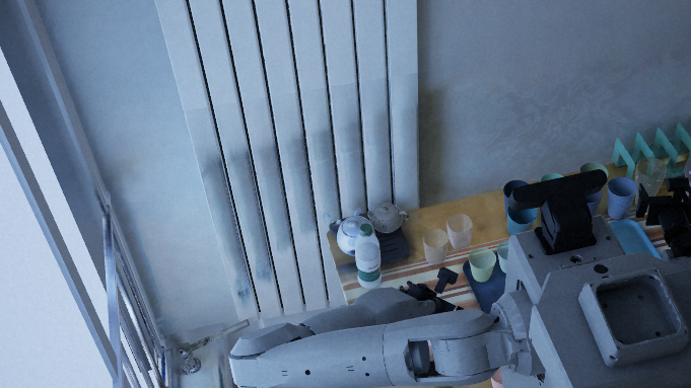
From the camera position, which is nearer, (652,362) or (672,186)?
(652,362)

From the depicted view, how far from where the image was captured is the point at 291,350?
1722 millimetres

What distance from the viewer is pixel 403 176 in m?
2.584

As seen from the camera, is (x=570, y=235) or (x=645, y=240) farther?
(x=645, y=240)

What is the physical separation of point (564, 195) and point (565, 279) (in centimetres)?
18.2

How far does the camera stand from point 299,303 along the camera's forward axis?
9.595 feet

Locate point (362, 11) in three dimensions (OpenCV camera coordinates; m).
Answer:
(0.041, -0.431, 2.152)

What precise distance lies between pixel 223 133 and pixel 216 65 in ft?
0.726

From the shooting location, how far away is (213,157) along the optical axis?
7.893 ft

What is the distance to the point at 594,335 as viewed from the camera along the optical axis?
1.420 metres

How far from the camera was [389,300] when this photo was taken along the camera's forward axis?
198.4 cm

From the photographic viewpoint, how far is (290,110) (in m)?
2.335

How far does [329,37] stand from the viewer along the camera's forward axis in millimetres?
2190

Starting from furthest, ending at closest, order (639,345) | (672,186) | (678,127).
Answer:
(678,127)
(672,186)
(639,345)

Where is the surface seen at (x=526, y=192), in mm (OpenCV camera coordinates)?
(319, -2, 1612)

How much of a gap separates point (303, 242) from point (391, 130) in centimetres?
47.7

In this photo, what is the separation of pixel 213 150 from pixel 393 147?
1.598ft

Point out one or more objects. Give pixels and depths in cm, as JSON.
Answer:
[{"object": "water bottle", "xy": [369, 256], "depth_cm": 237.7}, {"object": "blue tumbler", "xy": [624, 194], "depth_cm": 258.8}]
